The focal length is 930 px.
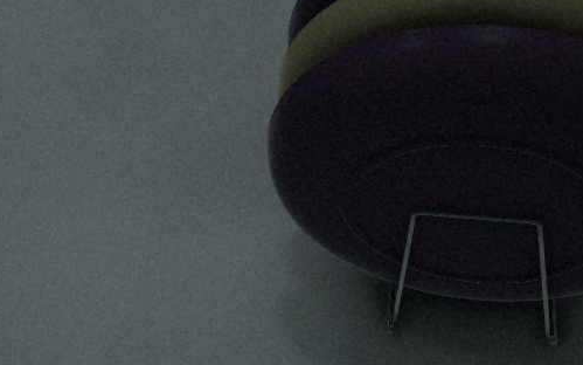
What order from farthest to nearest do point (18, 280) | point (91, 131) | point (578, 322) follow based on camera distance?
point (91, 131) → point (18, 280) → point (578, 322)

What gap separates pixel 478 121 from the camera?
35.8cm

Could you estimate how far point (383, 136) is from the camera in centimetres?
37.7

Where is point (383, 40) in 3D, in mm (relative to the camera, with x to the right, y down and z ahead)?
(36, -55, 360)

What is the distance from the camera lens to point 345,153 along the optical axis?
15.44 inches

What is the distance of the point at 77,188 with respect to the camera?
58.0 centimetres

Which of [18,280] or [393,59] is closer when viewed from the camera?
[393,59]

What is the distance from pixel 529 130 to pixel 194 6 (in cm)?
38.0

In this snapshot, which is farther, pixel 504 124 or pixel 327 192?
pixel 327 192

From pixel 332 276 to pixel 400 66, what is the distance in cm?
19.2

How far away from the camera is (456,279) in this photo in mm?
464

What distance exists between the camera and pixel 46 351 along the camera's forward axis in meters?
0.51

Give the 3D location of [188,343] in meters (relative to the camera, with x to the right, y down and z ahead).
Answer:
(-0.056, 0.087, 0.501)

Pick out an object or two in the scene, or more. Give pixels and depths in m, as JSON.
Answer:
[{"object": "silver wire plate rack", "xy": [552, 328], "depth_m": 0.475}]

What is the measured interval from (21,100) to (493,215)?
36.4 centimetres

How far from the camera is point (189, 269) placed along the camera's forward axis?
0.53 meters

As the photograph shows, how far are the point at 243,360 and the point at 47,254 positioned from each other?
0.469 ft

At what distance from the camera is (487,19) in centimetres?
36.7
